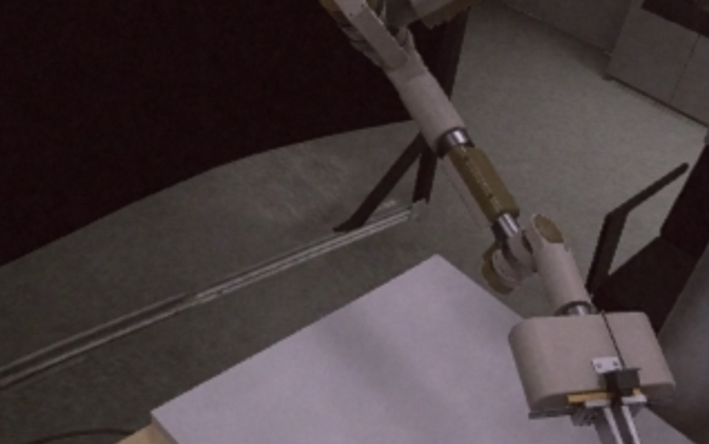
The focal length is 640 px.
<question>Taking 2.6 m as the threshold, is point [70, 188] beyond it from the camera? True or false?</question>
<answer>false</answer>
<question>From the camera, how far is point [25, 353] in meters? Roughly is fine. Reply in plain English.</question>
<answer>Maybe 1.7 m.</answer>
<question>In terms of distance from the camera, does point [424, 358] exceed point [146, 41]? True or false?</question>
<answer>false</answer>
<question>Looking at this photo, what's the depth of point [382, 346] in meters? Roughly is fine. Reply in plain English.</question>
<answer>The depth is 0.9 m.</answer>
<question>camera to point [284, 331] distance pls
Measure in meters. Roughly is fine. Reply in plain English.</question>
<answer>Its depth is about 1.9 m.</answer>
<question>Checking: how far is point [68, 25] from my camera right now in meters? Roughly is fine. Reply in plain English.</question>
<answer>That's 1.8 m.</answer>
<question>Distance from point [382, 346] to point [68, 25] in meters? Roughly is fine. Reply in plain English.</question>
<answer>About 1.3 m, straight-line.</answer>
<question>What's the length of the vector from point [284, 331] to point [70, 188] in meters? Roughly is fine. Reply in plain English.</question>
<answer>Estimated: 0.7 m.</answer>
